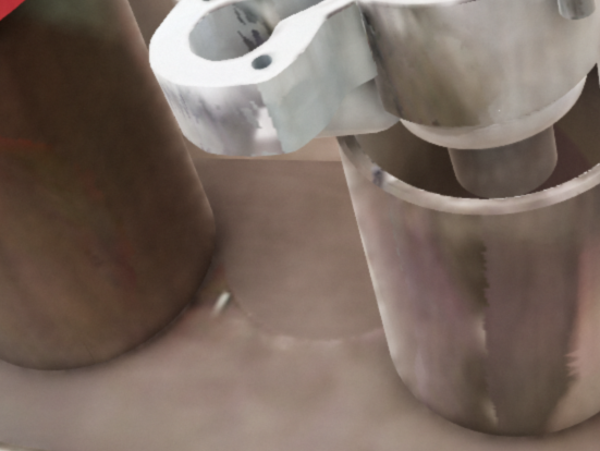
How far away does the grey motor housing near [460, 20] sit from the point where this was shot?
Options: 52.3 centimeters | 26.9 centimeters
26.9 centimeters
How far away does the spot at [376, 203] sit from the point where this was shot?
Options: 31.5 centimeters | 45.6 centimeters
31.5 centimeters
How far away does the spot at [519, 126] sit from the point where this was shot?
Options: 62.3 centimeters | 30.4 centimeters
30.4 centimeters
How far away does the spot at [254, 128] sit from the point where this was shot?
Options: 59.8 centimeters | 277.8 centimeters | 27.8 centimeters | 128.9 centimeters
27.8 centimeters
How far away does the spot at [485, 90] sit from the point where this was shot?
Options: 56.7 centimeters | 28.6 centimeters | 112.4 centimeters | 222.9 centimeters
28.6 centimeters
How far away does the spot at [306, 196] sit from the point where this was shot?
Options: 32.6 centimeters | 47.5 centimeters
47.5 centimeters
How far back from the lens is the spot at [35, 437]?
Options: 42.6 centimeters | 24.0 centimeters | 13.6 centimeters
42.6 centimeters
